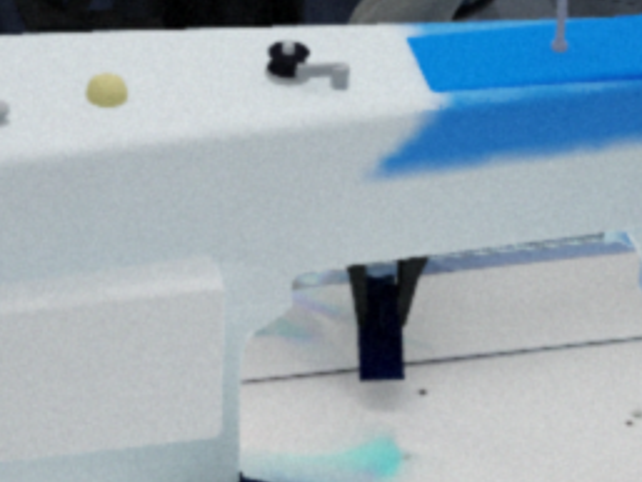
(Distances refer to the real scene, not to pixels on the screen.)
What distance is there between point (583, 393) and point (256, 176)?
31.0 cm

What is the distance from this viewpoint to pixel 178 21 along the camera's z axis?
308.4 centimetres

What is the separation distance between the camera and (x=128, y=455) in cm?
244.8

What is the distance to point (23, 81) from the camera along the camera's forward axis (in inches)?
94.26

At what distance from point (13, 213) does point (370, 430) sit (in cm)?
30.9

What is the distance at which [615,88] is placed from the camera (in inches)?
95.54

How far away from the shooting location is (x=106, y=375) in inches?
94.09

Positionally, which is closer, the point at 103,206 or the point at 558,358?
the point at 103,206

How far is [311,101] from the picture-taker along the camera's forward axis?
7.856 ft

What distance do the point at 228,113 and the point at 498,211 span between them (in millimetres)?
150

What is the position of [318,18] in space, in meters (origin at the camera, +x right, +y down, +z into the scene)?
(-0.002, -0.156, 3.547)

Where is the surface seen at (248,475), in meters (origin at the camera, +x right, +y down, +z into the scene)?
(-0.037, 0.118, 2.551)

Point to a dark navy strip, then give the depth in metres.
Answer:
(375, 338), 2.615 metres

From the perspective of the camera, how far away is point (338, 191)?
7.890 ft

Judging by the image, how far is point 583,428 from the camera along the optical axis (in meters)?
2.596

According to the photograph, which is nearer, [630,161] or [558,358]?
[630,161]

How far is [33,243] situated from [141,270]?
55mm

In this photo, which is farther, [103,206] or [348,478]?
[348,478]
